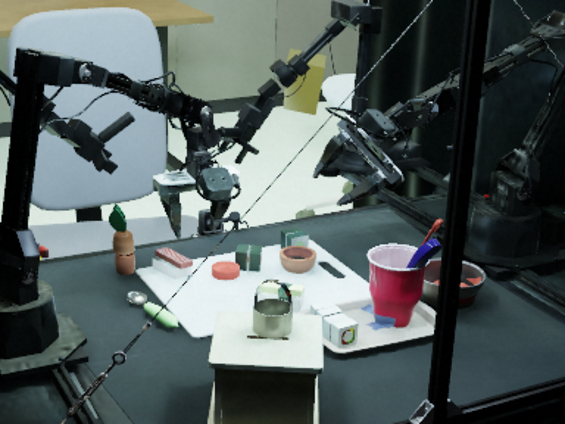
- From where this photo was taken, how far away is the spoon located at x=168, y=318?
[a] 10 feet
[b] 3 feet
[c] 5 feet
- c
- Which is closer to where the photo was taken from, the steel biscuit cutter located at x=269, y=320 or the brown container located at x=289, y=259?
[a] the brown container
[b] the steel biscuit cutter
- b
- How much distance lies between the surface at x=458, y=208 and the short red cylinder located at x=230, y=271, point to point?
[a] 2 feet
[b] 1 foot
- a
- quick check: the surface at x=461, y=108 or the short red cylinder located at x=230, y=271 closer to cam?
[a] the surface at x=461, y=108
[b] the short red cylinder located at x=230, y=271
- a
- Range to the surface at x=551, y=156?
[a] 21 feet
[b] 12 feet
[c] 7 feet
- c
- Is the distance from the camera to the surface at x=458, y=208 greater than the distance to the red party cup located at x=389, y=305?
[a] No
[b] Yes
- a
